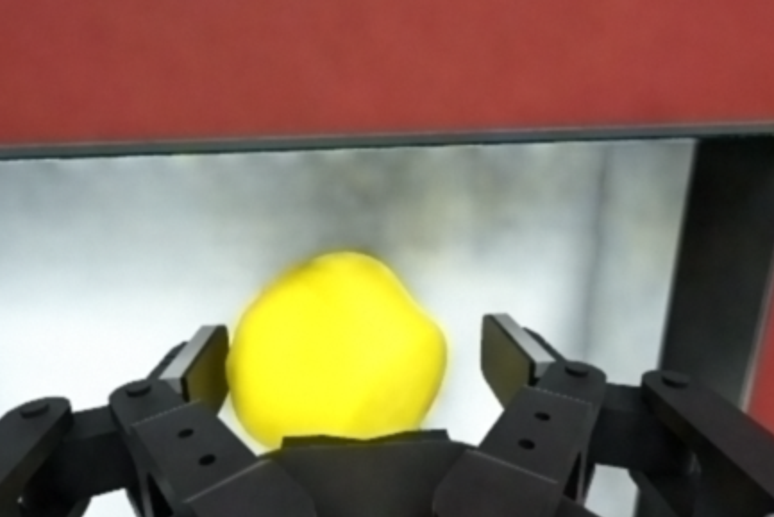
Operator: Using the camera on my hand, how far up or down is the spot at (x=462, y=258) from where I point?
Robot: 2.2 cm up.
Operator: Give the along-axis distance from the fingertip plane to the spot at (x=462, y=258).
Robot: 2.6 cm.
Operator: My hand camera: how far up or down to the spot at (x=168, y=81) from my aim?
Robot: 8.5 cm up.
Operator: Is the spot at (x=168, y=81) positioned to the left or right of the gripper in this frame?
Robot: Left.
Operator: Is the gap between the fingertips and the spot at (x=45, y=226) smaller than 29 cm? (yes/no)
Robot: Yes.
